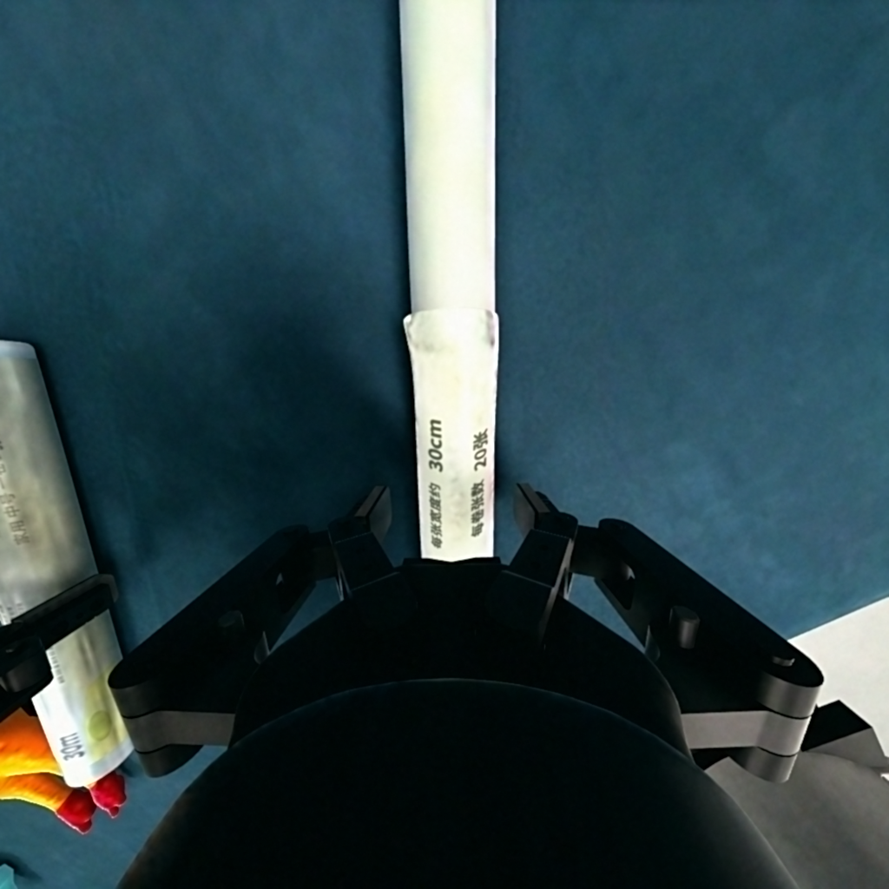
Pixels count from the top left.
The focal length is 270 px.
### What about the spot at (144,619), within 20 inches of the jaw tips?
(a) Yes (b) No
(a)

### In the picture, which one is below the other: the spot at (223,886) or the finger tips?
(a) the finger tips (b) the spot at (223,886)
(b)

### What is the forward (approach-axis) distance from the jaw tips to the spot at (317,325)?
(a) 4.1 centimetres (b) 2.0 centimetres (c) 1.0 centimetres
(b)

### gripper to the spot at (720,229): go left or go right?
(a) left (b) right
(b)

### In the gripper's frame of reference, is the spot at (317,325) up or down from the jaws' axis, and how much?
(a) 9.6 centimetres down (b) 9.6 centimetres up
(b)

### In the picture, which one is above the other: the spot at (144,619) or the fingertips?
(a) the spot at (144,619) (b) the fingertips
(b)

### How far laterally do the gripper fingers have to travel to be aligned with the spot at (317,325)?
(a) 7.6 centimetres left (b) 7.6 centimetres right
(a)

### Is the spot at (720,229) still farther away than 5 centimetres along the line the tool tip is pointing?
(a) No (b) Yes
(a)

